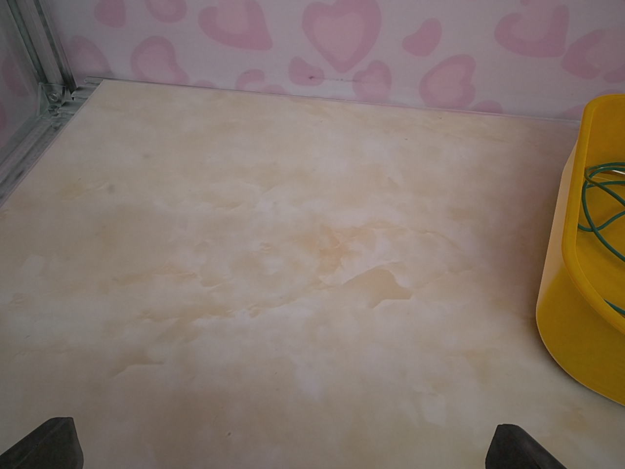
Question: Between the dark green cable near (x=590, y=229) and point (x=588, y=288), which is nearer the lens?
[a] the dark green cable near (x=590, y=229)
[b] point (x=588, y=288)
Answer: [b]

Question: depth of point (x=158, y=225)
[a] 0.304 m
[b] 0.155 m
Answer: [a]

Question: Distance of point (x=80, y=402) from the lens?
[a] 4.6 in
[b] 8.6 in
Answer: [b]

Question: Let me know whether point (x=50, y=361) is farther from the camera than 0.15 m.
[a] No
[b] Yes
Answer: [b]

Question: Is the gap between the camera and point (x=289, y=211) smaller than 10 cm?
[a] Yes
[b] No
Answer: [b]

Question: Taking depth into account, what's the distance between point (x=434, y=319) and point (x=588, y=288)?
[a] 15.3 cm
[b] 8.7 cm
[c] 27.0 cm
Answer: [b]

